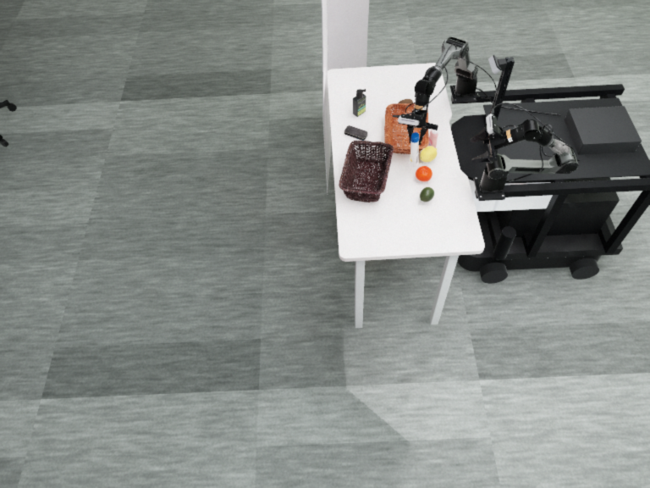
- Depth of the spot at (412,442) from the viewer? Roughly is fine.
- 2.5 m
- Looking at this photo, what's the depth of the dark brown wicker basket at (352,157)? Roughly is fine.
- 2.5 m
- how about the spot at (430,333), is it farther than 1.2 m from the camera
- yes
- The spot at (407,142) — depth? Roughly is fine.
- 2.5 m
